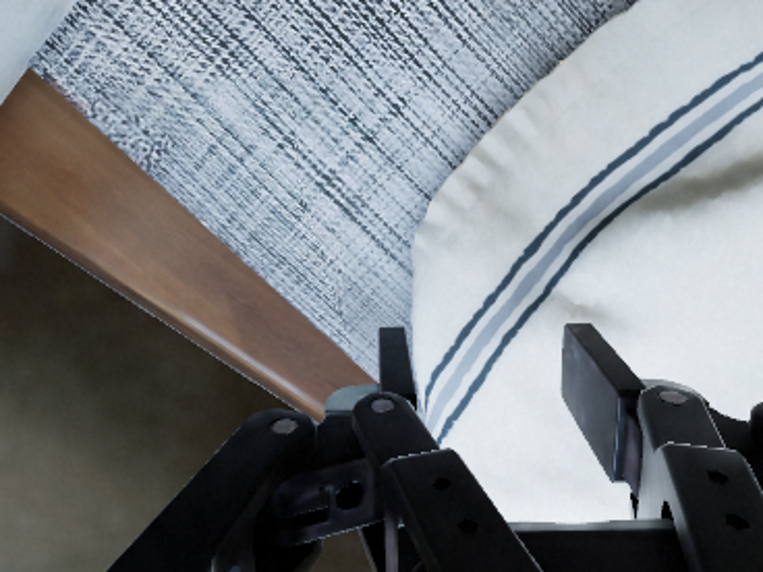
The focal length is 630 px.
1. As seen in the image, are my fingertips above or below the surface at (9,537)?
above
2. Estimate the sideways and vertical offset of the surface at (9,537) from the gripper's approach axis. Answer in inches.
5.7 left and 2.8 down
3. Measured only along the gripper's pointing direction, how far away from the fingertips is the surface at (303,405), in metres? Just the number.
0.043
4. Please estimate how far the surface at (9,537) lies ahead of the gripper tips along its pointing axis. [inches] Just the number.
0.6
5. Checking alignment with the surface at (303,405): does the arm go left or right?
left
